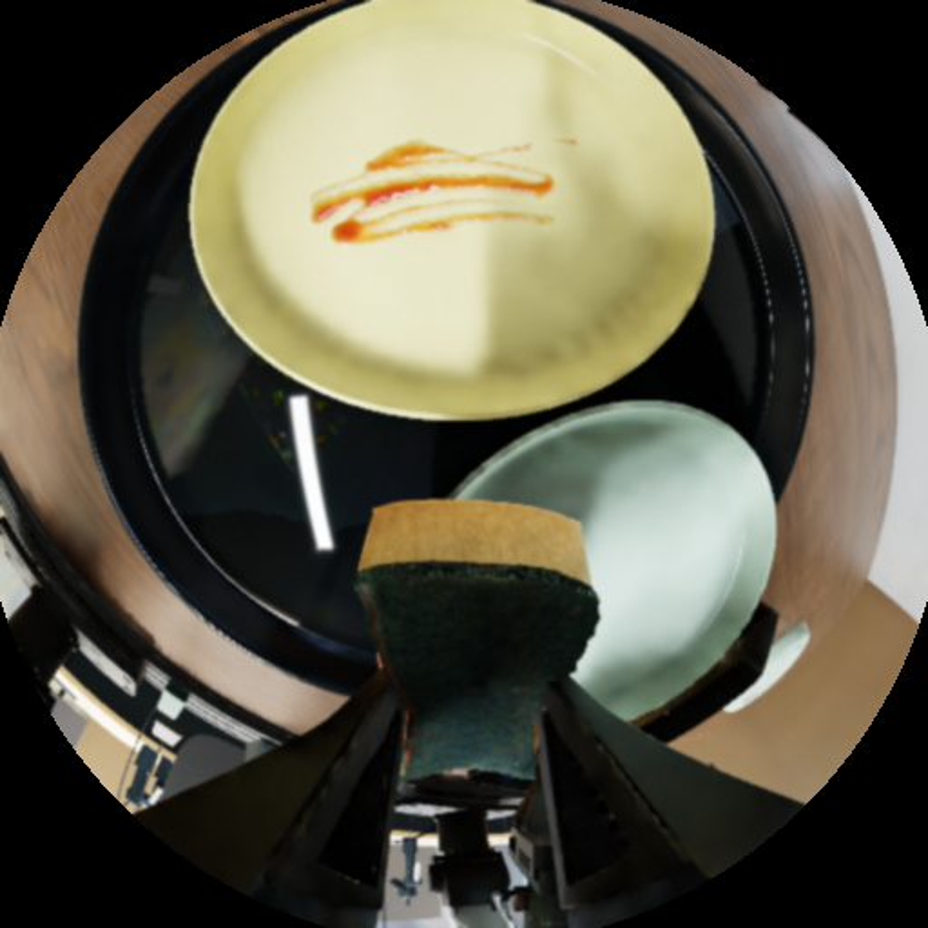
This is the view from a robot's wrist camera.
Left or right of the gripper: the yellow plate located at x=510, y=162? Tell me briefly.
It's right for the yellow plate located at x=510, y=162.
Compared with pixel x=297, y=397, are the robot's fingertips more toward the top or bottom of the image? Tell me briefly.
The robot's fingertips are nearer the bottom of the image than pixel x=297, y=397.
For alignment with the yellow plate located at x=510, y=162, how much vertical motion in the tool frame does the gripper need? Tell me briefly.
It's 6.3 in up.
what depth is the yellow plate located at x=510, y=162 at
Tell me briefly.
The yellow plate located at x=510, y=162 sits about 3.2 in away.
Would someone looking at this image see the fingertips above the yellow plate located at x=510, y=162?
No.
